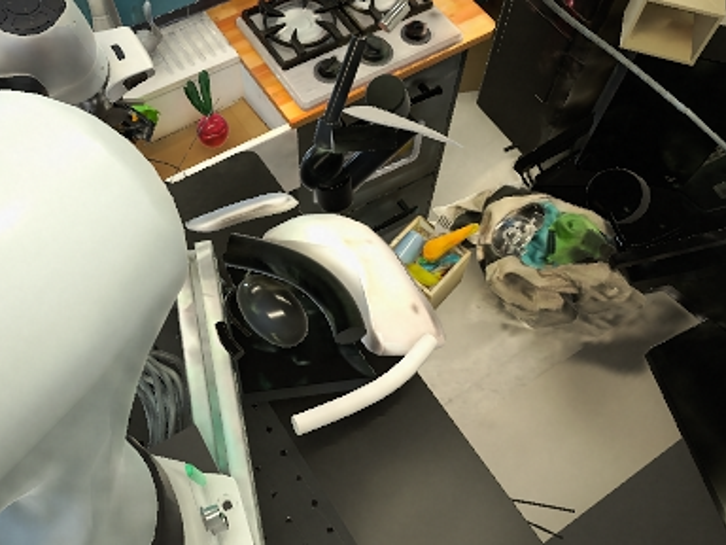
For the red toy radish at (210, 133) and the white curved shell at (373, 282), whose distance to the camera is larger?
the red toy radish

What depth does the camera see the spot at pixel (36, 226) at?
approximately 7.2 in

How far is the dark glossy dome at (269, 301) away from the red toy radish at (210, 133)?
approximately 20.2 in

